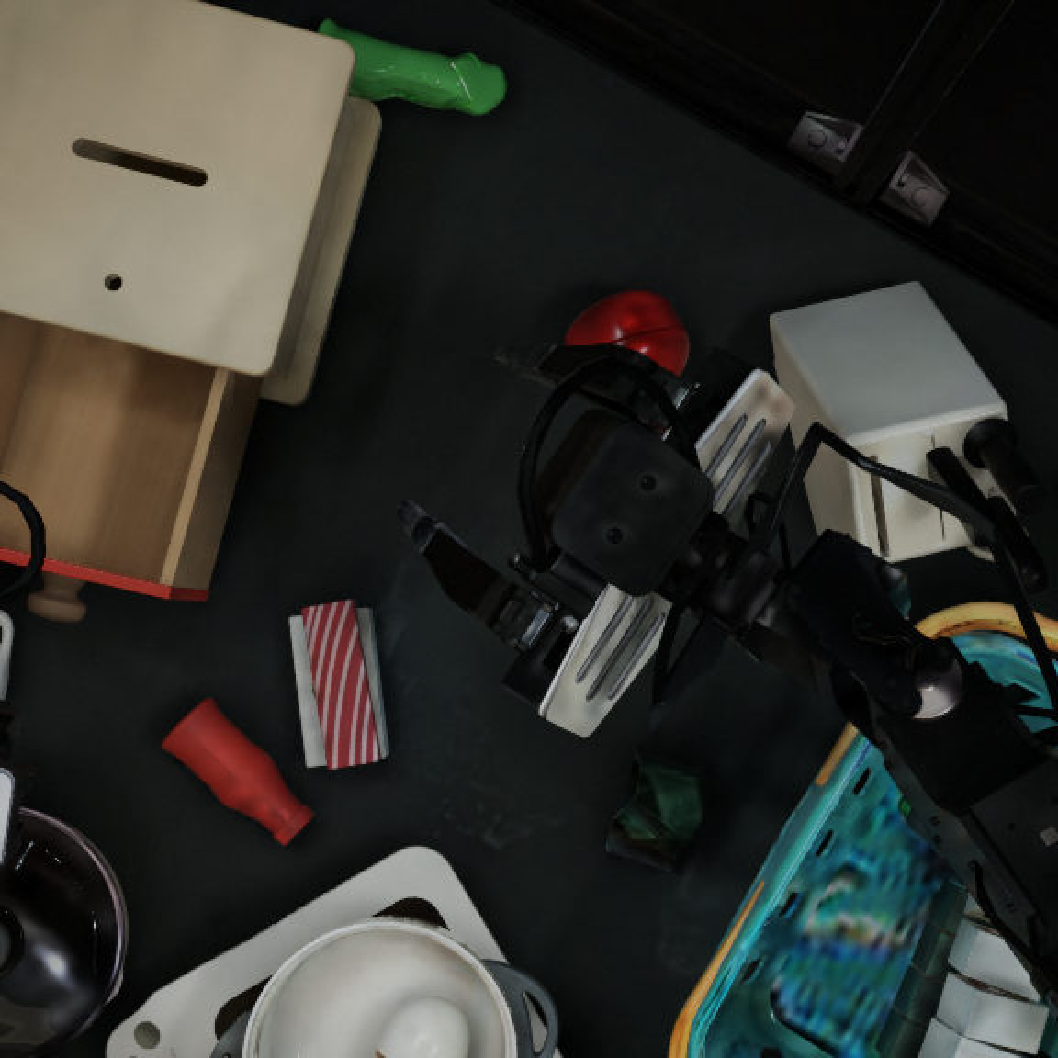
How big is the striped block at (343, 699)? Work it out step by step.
True size ≈ 7.6 cm
Edge pixels: (327, 602), (354, 765)
Size in pixels = √((354 - 327)² + (765 - 602)²) = 165 px
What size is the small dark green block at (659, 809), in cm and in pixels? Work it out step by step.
True size ≈ 5.3 cm
Edge pixels: (643, 863), (675, 758)
Size in pixels = √((675 - 643)² + (863 - 758)²) = 110 px
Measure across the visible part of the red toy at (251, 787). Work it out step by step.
True size ≈ 7.4 cm
Edge pixels: (182, 718), (297, 833)
Size in pixels = √((297 - 182)² + (833 - 718)²) = 163 px
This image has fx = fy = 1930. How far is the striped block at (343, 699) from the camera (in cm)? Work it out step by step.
Depth = focal length × true size / size in pixels = 1930 × 7.6 / 165 = 88.9 cm
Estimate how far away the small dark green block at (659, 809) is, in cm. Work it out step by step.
Depth = focal length × true size / size in pixels = 1930 × 5.3 / 110 = 93.0 cm
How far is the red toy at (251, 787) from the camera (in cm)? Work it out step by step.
Depth = focal length × true size / size in pixels = 1930 × 7.4 / 163 = 87.6 cm
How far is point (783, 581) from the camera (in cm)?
68.7
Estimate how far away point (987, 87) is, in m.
0.78
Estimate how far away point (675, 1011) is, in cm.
92.0
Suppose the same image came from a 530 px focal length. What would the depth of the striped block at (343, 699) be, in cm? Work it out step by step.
Depth = focal length × true size / size in pixels = 530 × 7.6 / 165 = 24.4 cm
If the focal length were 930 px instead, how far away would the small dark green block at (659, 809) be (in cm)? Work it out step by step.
Depth = focal length × true size / size in pixels = 930 × 5.3 / 110 = 44.8 cm
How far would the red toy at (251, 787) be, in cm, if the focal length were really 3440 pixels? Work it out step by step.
Depth = focal length × true size / size in pixels = 3440 × 7.4 / 163 = 156.2 cm
